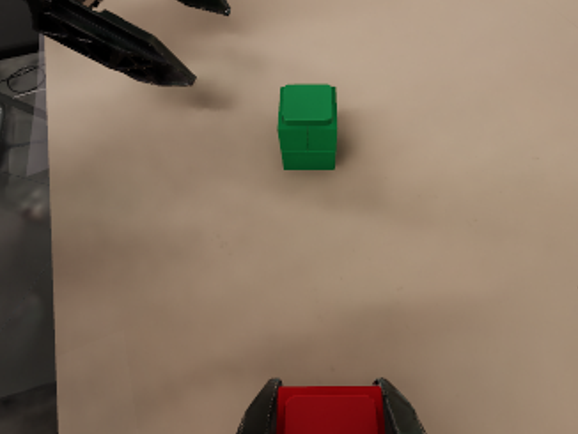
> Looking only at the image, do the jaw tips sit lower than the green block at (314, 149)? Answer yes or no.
Yes
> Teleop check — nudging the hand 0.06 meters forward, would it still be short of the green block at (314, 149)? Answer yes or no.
Yes
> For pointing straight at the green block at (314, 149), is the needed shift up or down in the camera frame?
Up
